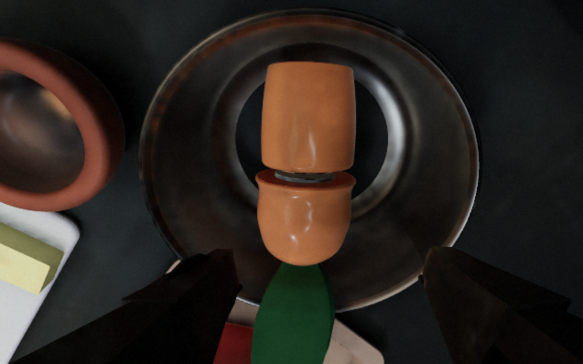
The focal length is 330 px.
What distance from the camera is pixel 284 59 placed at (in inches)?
5.57

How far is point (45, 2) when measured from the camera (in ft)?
0.458

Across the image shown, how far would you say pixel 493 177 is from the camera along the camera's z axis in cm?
16.1

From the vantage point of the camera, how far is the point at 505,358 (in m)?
0.066

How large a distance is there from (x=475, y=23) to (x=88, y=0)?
15.6cm

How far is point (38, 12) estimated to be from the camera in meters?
0.141

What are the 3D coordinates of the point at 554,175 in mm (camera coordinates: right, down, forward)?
(132, -3, 158)

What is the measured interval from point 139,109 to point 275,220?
8.7cm

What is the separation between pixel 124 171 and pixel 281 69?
105 millimetres

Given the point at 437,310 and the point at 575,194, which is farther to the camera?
the point at 575,194

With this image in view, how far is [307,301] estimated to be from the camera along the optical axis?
5.15 inches

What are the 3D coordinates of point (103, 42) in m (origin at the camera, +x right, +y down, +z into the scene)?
(-0.078, -0.059, 0.145)

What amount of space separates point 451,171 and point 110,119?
0.441ft

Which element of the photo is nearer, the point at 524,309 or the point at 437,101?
the point at 524,309

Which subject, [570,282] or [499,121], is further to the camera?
[570,282]

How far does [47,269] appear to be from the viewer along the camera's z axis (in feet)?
0.595

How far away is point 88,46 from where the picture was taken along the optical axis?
0.146 m
